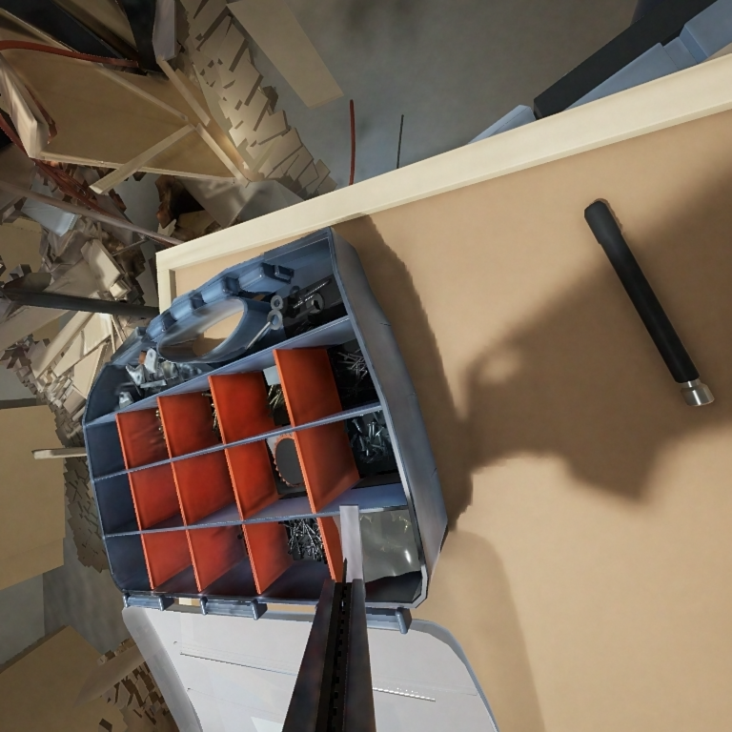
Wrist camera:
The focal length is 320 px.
Tell me how far into the scene the organizer box at [195, 669] sits, measured from the camera. In inches, please. Format: JSON Answer: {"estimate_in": 10.8}
I want the one farther from the camera, the black rod at [597, 210] or the red hose at [96, 59]. Format: JSON Answer: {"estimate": "red hose"}
Let me know the depth of the surface at [730, 157]. In inches, please. Format: JSON Answer: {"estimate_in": 5.4}
